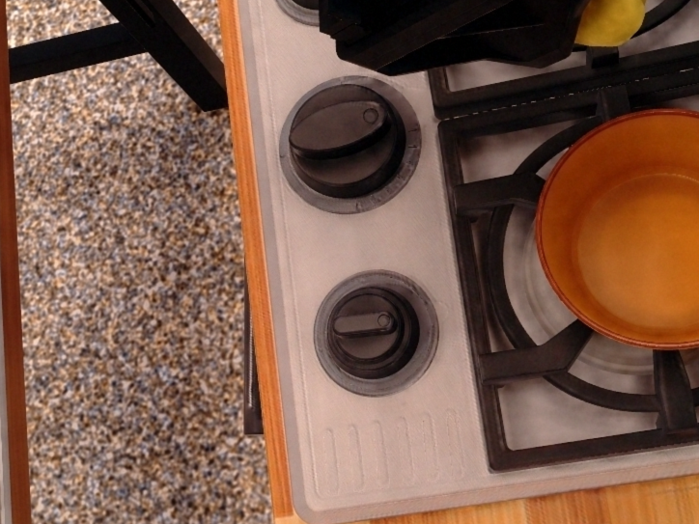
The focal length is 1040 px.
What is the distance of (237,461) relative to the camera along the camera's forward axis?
962 millimetres

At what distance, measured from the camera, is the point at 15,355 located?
0.47 m

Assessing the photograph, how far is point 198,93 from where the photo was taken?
101.0 cm

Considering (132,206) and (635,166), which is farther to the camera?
(132,206)

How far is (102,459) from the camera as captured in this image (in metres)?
0.99

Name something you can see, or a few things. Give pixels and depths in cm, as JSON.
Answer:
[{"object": "stove knob", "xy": [350, 151], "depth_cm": 40.6}, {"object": "orange bowl", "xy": [610, 236], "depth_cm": 37.0}]

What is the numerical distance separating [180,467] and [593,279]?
26.70 inches

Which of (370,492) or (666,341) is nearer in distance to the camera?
(666,341)

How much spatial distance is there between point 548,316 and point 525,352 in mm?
23

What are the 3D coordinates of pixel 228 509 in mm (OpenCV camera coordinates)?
(-111, 226, 954)

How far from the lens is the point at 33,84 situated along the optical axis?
1.11 m

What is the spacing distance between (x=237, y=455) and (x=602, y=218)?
652 millimetres

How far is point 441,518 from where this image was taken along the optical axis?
39.3cm

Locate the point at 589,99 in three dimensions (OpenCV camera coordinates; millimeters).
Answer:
(91, -62, 396)

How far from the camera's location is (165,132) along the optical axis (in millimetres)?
1060

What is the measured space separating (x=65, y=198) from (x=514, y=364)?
0.79 metres

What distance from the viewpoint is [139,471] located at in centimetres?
98.1
